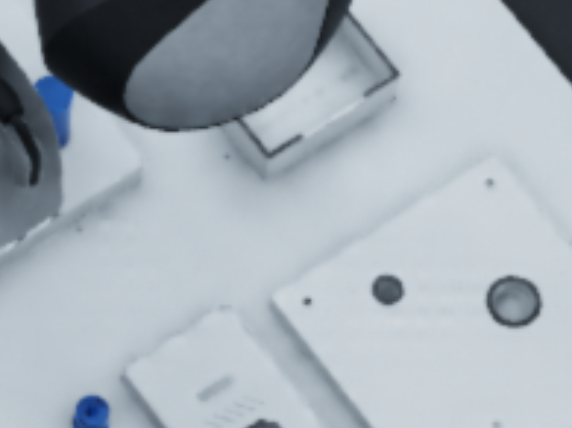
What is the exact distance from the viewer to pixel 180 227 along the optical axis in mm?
1439

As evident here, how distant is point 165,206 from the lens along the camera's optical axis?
144.2 cm

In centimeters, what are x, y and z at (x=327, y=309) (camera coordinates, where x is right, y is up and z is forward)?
(1.6, -3.7, 142.1)

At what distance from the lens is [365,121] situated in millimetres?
1466

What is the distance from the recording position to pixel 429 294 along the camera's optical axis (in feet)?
4.684

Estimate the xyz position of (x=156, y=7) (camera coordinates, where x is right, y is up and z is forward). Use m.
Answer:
(-0.040, 0.064, 1.137)

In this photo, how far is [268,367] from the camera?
4.622 ft

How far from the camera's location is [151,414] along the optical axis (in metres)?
1.402

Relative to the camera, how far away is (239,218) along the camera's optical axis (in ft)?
4.735

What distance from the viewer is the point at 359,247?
4.702ft

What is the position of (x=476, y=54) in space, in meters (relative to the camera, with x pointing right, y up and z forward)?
(0.077, 0.064, 1.483)

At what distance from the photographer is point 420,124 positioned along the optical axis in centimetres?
146.8
